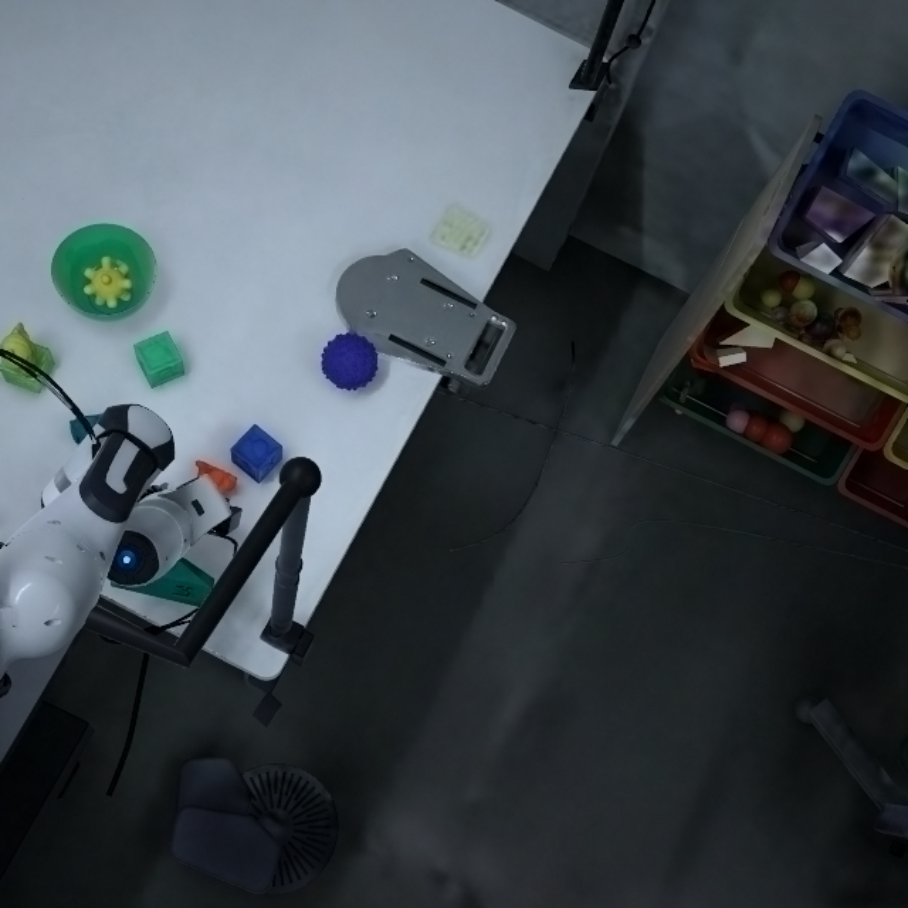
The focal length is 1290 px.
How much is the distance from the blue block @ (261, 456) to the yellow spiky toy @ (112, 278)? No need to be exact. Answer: 0.4 m
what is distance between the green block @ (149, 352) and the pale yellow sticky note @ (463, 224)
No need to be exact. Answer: 0.5 m
